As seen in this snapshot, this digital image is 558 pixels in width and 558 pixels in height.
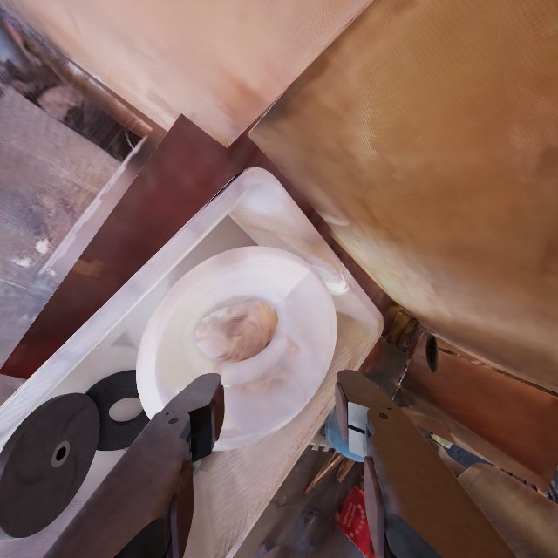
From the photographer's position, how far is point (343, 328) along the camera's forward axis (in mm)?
518

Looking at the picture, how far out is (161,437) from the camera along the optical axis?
11.0cm

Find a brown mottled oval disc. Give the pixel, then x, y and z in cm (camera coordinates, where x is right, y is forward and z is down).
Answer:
(258, 329), at (-4.5, 46.7, 10.9)

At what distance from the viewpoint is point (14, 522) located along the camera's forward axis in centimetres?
23.3

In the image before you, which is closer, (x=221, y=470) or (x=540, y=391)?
(x=221, y=470)

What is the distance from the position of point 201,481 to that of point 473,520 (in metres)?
0.608

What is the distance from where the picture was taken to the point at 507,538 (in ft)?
1.429

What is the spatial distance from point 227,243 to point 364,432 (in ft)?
1.275

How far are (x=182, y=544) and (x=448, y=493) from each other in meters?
0.106

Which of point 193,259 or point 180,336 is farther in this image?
point 193,259

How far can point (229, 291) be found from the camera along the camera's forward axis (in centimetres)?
44.2

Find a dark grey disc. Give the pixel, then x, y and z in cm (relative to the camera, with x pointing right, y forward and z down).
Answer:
[62,459], at (-29.7, 29.4, 24.7)

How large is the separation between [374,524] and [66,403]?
0.416m

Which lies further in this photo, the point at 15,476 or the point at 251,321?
the point at 251,321

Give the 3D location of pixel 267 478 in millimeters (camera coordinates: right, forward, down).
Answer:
(-23, 412, 382)

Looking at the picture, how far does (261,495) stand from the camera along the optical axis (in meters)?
0.399

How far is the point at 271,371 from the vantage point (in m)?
0.486

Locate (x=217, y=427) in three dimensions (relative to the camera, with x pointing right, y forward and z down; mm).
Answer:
(-42, 147, 102)

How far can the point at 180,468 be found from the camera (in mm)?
94

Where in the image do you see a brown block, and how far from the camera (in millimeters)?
(409,327), 956 millimeters
